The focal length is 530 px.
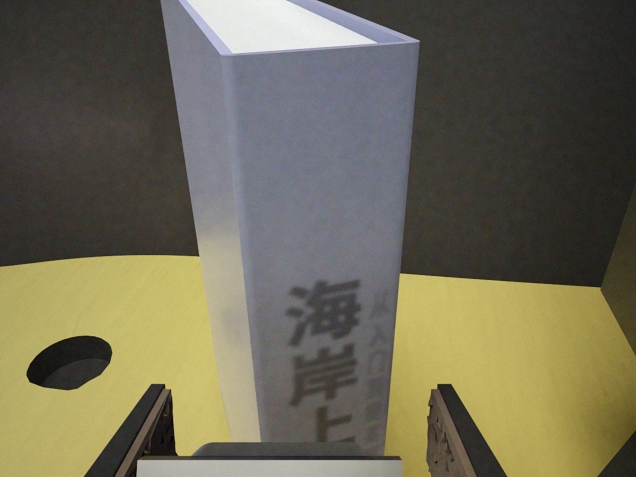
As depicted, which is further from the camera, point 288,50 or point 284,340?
point 284,340

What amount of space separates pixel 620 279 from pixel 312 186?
188 millimetres

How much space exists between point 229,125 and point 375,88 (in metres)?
0.026

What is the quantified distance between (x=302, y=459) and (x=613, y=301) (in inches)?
8.72

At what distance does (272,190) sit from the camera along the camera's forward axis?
0.093m

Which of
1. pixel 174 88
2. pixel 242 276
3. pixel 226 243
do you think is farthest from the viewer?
pixel 174 88

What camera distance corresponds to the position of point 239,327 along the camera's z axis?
131 mm

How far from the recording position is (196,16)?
0.113 metres

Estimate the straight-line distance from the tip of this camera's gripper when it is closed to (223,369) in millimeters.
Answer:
101

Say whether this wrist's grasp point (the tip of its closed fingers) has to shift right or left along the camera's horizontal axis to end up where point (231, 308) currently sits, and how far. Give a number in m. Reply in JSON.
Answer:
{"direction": "left", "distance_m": 0.018}

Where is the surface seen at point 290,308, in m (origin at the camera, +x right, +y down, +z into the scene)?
(-0.006, 0.014, 0.108)

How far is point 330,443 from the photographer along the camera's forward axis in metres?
0.069

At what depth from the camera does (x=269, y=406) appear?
0.396 feet

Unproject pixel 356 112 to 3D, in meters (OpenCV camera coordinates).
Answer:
(0.007, -0.022, 0.091)

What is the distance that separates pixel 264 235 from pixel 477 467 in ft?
0.233

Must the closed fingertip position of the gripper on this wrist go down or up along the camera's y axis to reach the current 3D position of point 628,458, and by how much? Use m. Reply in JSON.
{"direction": "down", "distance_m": 0.047}

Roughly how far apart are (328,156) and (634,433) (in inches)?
9.14

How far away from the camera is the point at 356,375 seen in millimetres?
124

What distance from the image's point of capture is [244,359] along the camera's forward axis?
0.436ft

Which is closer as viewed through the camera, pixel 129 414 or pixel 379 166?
pixel 379 166

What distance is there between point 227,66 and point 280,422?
0.271 feet

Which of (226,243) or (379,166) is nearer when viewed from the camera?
(379,166)

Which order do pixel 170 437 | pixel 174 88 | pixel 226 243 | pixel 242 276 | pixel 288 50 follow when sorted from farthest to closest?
pixel 174 88 → pixel 170 437 → pixel 226 243 → pixel 242 276 → pixel 288 50

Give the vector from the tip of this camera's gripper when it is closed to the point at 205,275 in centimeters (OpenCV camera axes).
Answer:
(-5.0, -3.7, 10.3)

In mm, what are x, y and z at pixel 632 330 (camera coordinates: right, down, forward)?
(128, 37, 213)

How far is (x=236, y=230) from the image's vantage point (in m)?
0.101

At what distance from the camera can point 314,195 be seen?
9.6cm
